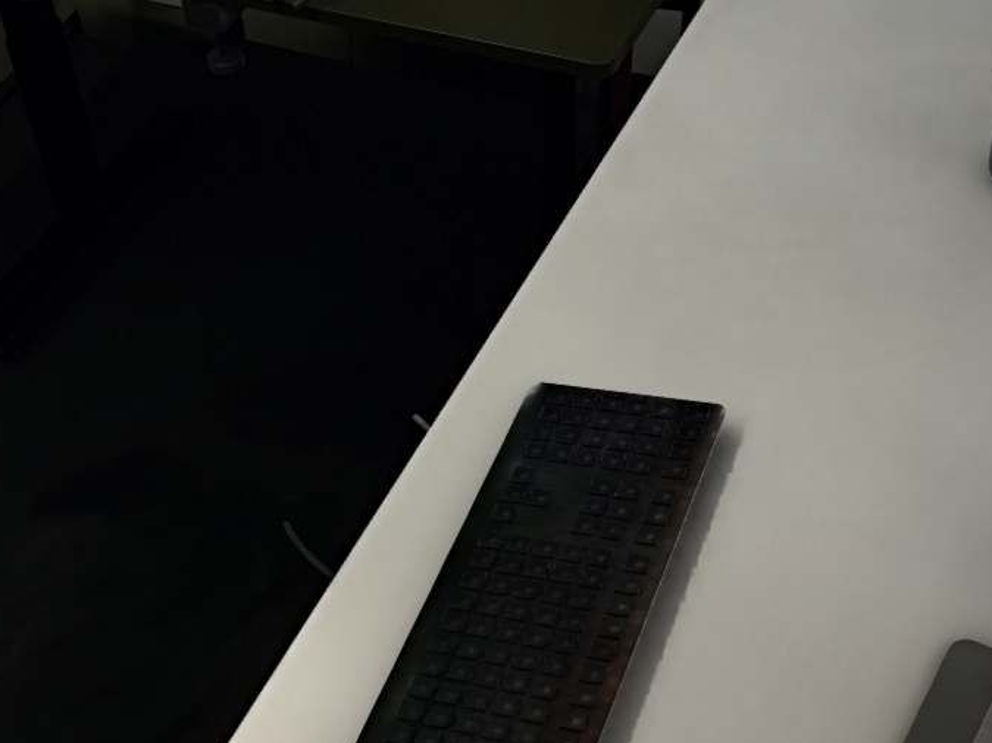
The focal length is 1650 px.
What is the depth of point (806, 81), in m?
1.515
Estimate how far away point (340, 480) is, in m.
2.376
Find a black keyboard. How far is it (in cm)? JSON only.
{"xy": [465, 742], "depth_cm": 107.0}
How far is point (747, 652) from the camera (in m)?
1.112
